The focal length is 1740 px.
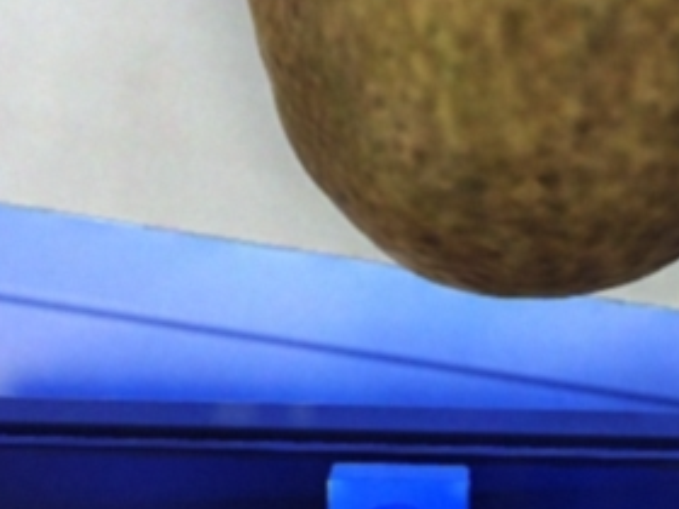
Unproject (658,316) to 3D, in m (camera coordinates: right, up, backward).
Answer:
(0.174, -0.034, -0.939)

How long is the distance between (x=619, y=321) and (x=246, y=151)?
0.768 m

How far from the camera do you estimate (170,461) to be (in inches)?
32.47

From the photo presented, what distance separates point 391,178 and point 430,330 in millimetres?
810

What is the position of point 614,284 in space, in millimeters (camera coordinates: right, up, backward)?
(24, -3, -153)

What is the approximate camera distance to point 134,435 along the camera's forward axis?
85.0 cm

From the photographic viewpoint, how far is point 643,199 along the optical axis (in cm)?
13.9

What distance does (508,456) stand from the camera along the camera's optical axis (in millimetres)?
813

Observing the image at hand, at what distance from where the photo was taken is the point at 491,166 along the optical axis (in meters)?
0.138

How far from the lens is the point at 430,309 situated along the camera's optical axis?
0.949 m

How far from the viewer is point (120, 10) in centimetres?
19.1

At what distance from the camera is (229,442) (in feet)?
2.744

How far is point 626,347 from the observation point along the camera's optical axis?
0.943m

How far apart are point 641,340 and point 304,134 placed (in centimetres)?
81.0

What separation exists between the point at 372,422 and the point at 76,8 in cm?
68.2

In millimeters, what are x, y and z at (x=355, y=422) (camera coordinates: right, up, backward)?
(8, -83, -863)
